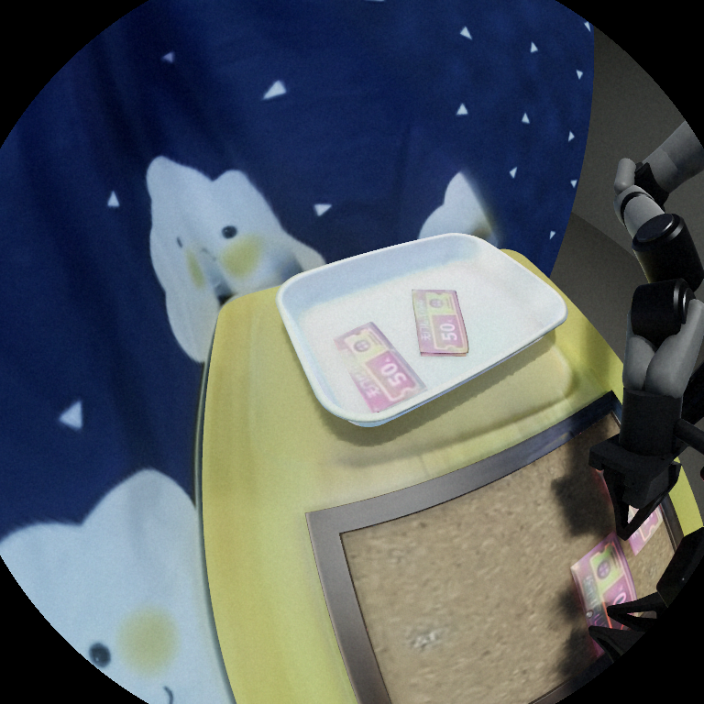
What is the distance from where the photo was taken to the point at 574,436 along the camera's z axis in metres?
0.233

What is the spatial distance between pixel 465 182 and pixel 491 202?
8.3 cm

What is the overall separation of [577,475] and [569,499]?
2.9cm

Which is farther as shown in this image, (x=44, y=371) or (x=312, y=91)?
(x=312, y=91)

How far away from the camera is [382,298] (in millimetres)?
421

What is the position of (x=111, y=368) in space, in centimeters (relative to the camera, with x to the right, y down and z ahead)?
(-22.1, 1.5, 19.1)

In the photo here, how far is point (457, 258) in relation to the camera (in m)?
0.468

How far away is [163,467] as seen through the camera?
9.02 inches

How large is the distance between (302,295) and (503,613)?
0.456m

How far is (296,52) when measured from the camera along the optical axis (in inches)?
8.08

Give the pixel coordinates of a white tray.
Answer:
(487,301)

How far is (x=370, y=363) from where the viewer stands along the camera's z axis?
1.113 ft

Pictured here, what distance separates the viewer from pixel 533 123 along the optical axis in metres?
0.315

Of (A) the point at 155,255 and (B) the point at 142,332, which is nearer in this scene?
(B) the point at 142,332

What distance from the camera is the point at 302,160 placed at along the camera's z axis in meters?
0.330

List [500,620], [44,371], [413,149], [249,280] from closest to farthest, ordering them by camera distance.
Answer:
[44,371] < [500,620] < [413,149] < [249,280]

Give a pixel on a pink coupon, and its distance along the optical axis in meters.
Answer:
(371, 353), 0.349 meters

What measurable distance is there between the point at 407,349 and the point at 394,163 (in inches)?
11.36

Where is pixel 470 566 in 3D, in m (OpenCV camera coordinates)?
(0.103, 0.187, 0.177)
